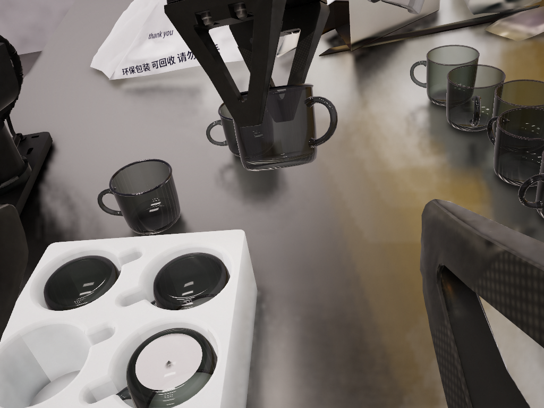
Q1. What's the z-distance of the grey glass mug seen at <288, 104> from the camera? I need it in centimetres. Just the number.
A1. 31

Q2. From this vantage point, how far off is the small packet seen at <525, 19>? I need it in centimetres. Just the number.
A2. 72

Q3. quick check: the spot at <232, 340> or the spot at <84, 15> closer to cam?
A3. spot at <232, 340>

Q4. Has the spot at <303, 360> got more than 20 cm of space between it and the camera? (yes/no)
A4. yes

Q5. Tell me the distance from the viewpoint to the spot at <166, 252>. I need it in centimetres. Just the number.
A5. 35

